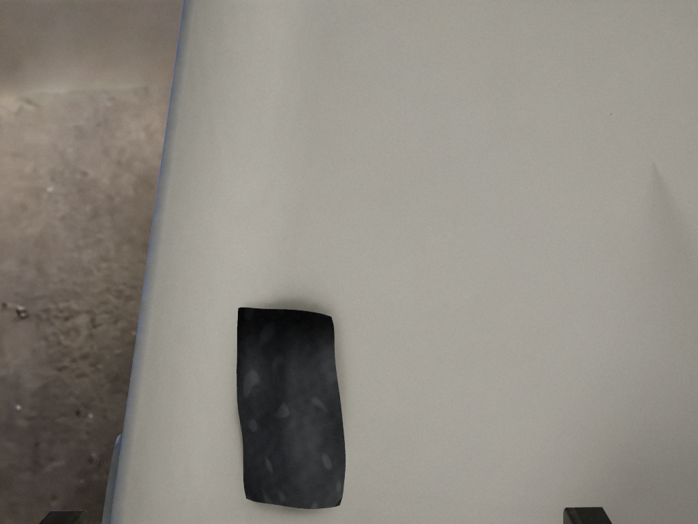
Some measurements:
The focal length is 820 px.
- Camera-to-point (464, 26) range?
(A) 11.1 inches
(B) 16.4 inches
- A
- Let me know the depth of the dark rectangular slab seen at (281, 407).
(A) 28.9 inches
(B) 10.3 inches
(C) 6.1 inches
(D) 17.2 inches
- B
- Give me the range from the camera to point (371, 237).
(A) 10.7 inches
(B) 5.7 inches
- A
